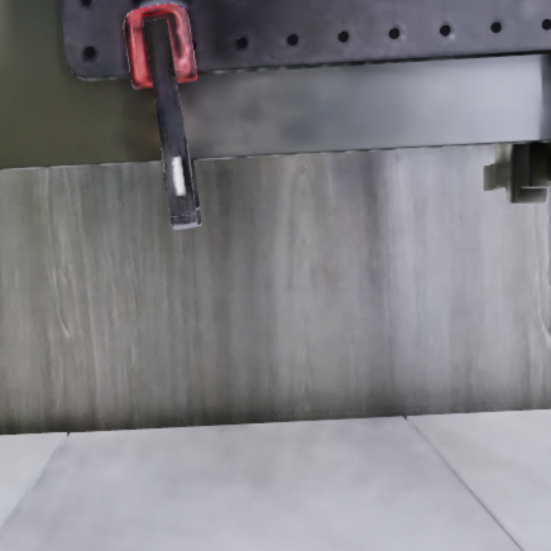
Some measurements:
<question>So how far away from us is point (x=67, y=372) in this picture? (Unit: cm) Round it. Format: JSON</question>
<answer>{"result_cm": 125}</answer>
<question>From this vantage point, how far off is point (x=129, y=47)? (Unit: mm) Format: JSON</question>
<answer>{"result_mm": 430}</answer>
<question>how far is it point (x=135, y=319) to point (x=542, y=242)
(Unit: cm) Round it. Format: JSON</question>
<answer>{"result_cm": 59}</answer>
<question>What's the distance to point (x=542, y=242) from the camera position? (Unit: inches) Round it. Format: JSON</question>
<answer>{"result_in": 50}</answer>
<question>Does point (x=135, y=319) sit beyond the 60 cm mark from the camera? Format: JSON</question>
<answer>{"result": true}</answer>
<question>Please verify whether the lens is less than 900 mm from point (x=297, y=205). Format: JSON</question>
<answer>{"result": false}</answer>
